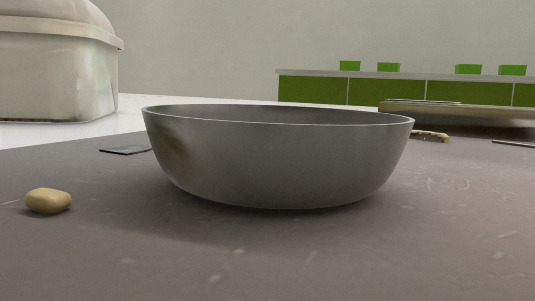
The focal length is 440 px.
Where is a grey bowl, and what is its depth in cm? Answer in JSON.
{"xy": [252, 149], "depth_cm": 11.2}
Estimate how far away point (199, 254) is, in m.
0.09
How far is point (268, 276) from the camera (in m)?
0.08
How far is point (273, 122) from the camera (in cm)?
19.7
